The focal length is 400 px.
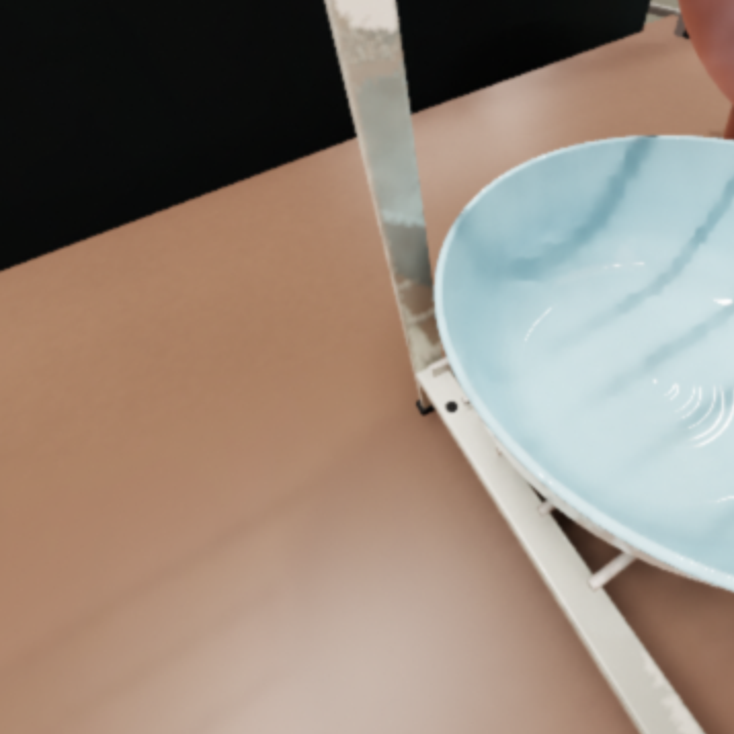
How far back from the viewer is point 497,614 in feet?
0.392

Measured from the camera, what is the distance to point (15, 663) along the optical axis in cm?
15.5

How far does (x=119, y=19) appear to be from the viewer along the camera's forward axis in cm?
22.0

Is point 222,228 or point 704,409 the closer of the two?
point 704,409

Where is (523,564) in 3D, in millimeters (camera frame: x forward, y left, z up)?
(123, -53, -60)

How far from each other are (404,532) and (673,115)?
13.15 inches

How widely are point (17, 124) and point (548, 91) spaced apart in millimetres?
346

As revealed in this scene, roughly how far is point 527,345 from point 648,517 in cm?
5.6

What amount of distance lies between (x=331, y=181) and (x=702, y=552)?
0.275 metres

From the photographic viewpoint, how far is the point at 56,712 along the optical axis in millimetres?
144

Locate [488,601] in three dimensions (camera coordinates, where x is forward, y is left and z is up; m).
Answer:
(0.122, -0.041, -0.069)

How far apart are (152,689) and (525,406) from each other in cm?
13.1

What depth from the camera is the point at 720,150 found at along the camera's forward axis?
3.48 inches

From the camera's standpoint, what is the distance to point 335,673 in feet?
0.413

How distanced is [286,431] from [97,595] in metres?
0.072

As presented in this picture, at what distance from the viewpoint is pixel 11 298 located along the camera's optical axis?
0.269 meters

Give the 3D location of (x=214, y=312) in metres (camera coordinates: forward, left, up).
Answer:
(0.224, 0.067, 0.031)

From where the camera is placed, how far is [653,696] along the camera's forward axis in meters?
0.078

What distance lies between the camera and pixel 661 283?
0.114m
